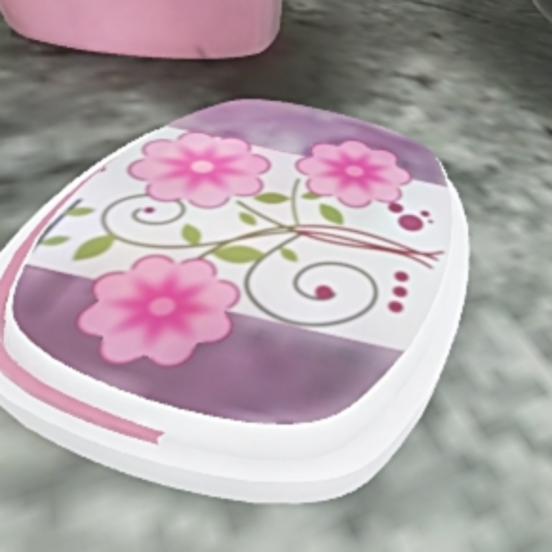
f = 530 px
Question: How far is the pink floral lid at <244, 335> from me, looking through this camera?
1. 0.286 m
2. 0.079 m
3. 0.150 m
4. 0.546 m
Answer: 3.

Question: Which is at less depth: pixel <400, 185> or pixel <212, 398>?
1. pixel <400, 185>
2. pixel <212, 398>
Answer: 2.

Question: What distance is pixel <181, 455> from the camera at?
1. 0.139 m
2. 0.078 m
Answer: 1.

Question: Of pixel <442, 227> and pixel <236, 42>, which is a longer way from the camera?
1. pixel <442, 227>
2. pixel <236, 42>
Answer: 2.

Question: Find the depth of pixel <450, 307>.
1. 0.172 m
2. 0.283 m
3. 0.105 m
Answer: 1.

